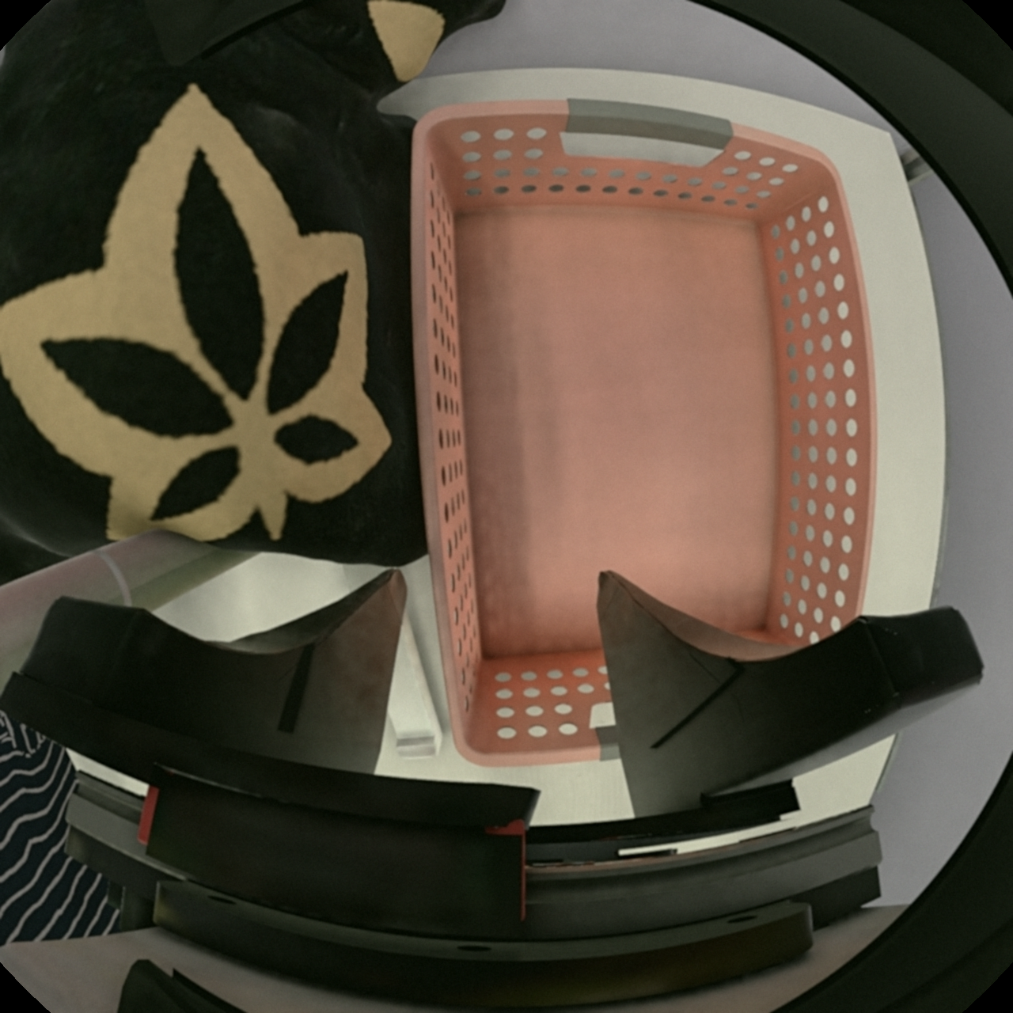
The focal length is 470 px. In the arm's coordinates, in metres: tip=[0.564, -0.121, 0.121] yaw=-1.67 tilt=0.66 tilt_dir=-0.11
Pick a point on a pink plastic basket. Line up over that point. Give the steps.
Pink plastic basket: at (666, 476)
Where the gripper would land: (504, 503)
Offset right in the picture ≈ 0.093 m
Offset up in the picture ≈ 0.016 m
Picture right, in the arm's axes = (cos(yaw), sin(yaw)) = (cos(-1.67), sin(-1.67)) = (-0.099, -0.995)
Picture up, in the arm's axes = (-sin(yaw), cos(yaw)) = (0.995, -0.099)
Move = offset right · picture right + offset up · picture up = 0.093 · (-0.099, -0.995) + 0.016 · (0.995, -0.099) = (0.007, -0.094) m
New position = tip + move = (0.564, -0.121) + (0.007, -0.094) = (0.571, -0.215) m
Length of the move = √(0.007² + (-0.094)²) = 0.094 m
Lined up before moving (within 0.02 m)? 0.094 ≥ 0.02, so no
